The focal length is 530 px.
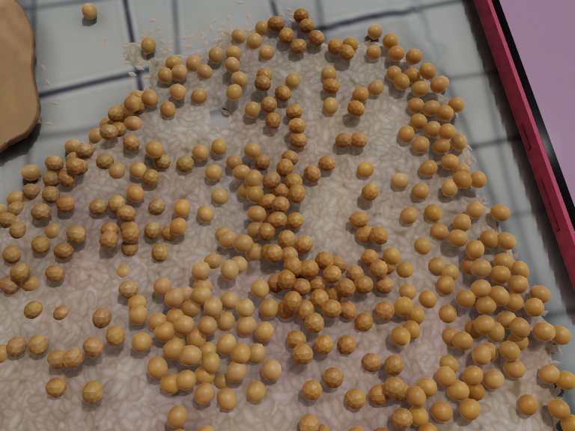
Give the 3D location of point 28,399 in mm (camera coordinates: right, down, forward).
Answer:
(-77, 55, 156)

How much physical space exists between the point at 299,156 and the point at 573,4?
117 mm

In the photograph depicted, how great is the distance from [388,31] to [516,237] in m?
0.09

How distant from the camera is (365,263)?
16.9 cm

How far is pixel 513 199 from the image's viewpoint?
0.18 meters

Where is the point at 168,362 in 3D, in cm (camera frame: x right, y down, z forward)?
(-3.6, 4.4, 15.7)

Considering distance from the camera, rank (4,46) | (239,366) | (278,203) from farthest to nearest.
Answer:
(4,46)
(278,203)
(239,366)

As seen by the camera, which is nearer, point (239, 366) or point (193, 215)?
point (239, 366)

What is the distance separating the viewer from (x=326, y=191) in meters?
0.18

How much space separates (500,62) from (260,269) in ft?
0.38

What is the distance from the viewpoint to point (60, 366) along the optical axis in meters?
0.15

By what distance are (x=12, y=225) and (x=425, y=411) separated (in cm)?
14.5

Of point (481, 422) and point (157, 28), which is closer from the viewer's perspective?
point (481, 422)

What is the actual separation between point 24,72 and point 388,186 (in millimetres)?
143

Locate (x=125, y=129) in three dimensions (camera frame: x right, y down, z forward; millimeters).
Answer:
(-58, -31, 189)

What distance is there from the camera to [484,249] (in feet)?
0.57

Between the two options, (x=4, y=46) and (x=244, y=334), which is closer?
(x=244, y=334)

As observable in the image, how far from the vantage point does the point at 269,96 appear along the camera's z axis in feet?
0.65

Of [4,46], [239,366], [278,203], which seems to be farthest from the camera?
[4,46]

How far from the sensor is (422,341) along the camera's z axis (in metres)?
0.16

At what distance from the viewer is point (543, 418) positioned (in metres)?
0.16

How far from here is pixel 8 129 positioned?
0.19m
